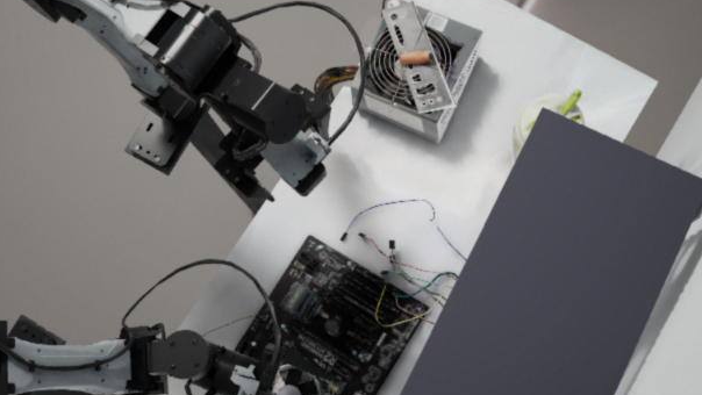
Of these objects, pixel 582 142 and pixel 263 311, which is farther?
pixel 263 311

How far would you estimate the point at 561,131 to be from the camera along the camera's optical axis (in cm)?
91.2

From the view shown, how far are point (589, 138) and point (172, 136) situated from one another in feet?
2.311

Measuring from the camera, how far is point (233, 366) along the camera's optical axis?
43.93 inches

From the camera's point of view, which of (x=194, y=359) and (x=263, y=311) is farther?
(x=263, y=311)

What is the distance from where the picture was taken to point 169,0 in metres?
0.910

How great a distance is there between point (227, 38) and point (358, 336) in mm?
537

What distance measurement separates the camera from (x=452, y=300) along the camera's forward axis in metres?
0.882

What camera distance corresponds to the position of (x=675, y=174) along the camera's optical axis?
893mm

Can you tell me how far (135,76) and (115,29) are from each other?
0.908 feet

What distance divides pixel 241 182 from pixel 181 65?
0.200m

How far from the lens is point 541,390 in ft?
2.811

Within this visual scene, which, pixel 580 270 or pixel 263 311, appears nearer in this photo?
pixel 580 270

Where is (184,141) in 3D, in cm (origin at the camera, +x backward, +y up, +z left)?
(-138.8, 8.7, 25.8)

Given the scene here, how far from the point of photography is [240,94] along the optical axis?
0.911 metres

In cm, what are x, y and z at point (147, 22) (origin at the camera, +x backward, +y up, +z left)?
(-91.4, 17.9, 20.8)

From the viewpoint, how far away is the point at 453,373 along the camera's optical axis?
86.6 centimetres
